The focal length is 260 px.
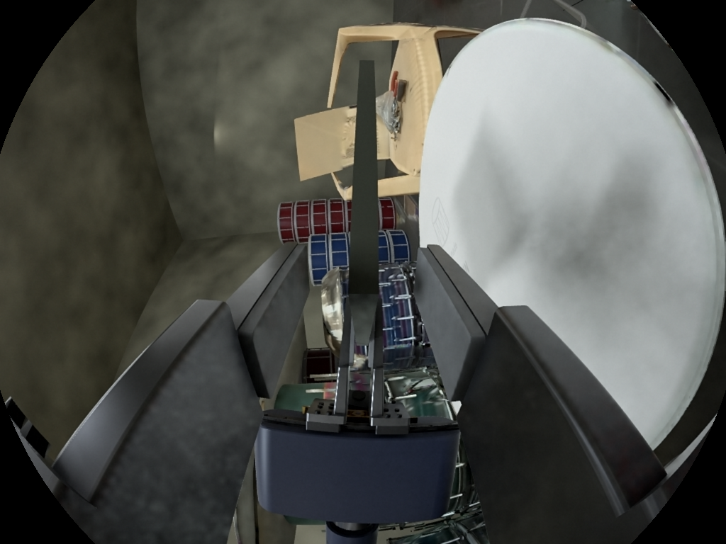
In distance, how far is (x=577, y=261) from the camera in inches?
5.39

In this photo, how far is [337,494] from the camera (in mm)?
142

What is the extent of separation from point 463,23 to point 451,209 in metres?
1.238

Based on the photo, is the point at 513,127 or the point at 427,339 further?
the point at 427,339

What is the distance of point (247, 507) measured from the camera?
1.061ft

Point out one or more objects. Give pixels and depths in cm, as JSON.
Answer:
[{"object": "metal bowl", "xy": [328, 297], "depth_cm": 98.4}]

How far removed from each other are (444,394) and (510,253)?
1.727 feet

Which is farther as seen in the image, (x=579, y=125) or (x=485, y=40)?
(x=485, y=40)

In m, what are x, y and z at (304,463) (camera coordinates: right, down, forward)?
(-0.041, 0.134, 0.147)

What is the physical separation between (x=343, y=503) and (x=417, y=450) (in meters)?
0.070

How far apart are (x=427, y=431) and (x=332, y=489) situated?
0.082 m

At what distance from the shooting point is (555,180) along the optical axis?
0.483 ft

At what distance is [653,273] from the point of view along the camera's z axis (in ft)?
0.246

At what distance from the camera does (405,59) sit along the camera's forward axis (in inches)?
24.33

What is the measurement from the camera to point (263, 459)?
14.8cm

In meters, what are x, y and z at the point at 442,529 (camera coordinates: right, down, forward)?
(0.217, 0.702, 0.446)

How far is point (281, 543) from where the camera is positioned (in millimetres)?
383

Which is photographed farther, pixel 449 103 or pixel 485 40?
pixel 449 103
